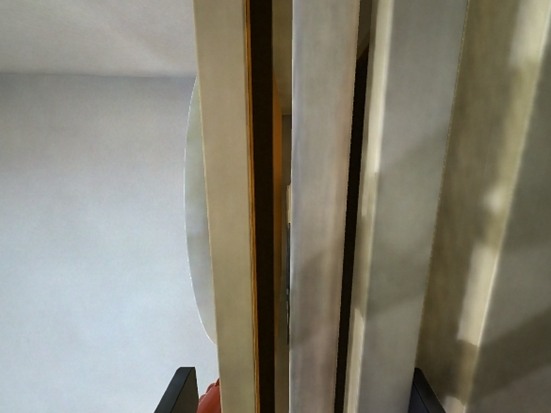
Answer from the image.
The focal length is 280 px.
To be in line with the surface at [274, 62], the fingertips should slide 2 cm to the left.
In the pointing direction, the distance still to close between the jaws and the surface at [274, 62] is 18 cm.
